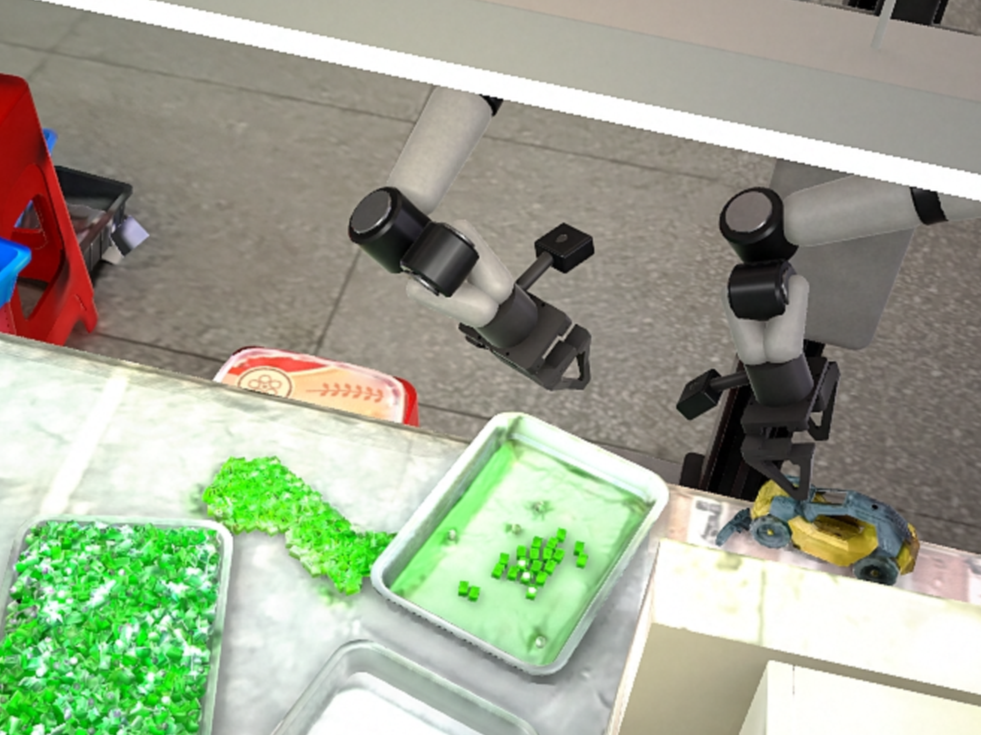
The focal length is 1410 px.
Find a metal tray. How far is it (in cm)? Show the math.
Pixel: (456, 543)
Endpoints: (438, 484), (610, 592)
Apparent span = sqrt((610 - 438)^2 + (592 - 484)^2) = 203 px
Actual span ≈ 21.1 cm
Distance from the camera = focal length * actual span / apparent span = 1410 * 21.1 / 203 = 146.6 cm
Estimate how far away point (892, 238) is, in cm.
158.9
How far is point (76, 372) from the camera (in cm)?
158.1
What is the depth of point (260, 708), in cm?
127.7
